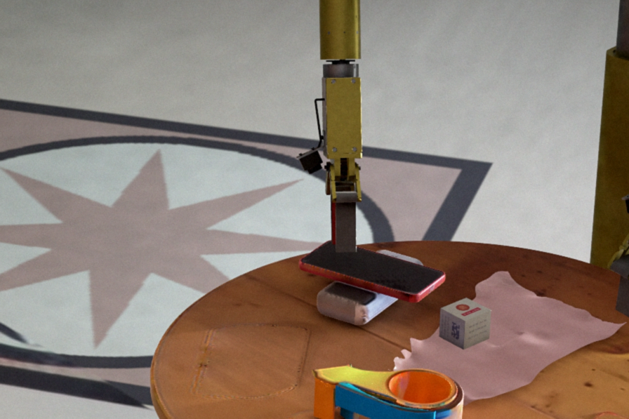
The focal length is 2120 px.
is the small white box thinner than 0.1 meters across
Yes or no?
Yes.
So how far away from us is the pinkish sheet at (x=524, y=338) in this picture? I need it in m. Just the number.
2.47
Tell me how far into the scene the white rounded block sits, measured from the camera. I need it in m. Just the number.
2.50
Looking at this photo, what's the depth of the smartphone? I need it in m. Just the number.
2.55
